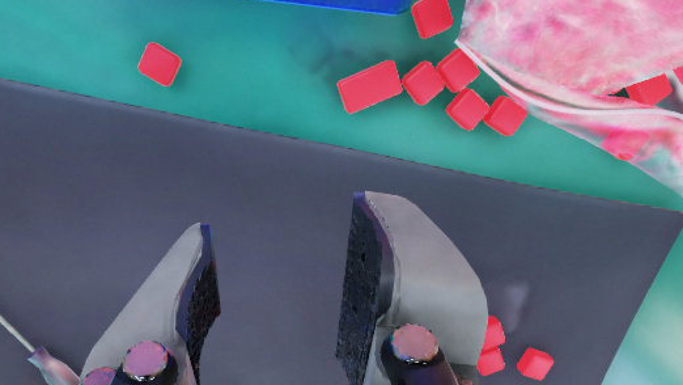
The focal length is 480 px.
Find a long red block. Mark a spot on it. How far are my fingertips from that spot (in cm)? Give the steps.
Where the fingertips would meet: pixel (280, 230), depth ≈ 13.3 cm
Long red block: pixel (359, 87), depth ≈ 17.4 cm
Forward = object depth − fingertip depth = 17.4 − 13.3 = 4.1 cm
Right of the fingertips ≈ 2.8 cm
Down from the fingertips ≈ -5.4 cm
Total distance = √(forward² + right² + down²) = √(4.1² + 2.8² + (-5.4)²) = 7.3 cm
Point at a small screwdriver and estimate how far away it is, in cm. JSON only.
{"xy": [64, 373], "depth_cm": 21.4}
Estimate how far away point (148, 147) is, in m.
0.18
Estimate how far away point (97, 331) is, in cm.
21.3
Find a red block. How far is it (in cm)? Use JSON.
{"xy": [436, 5], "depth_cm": 16.5}
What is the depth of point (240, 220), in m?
0.20
